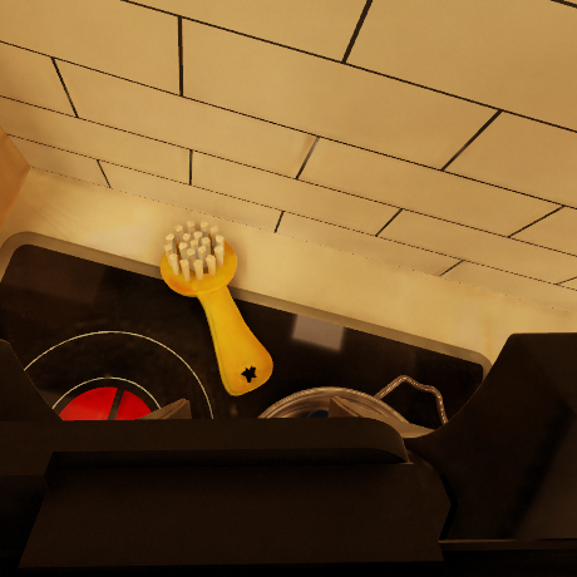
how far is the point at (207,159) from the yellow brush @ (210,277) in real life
approx. 6.4 centimeters
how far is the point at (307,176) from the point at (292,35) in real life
approx. 8.0 centimeters
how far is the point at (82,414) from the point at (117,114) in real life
approx. 14.4 centimeters
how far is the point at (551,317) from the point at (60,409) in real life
approx. 27.7 centimeters
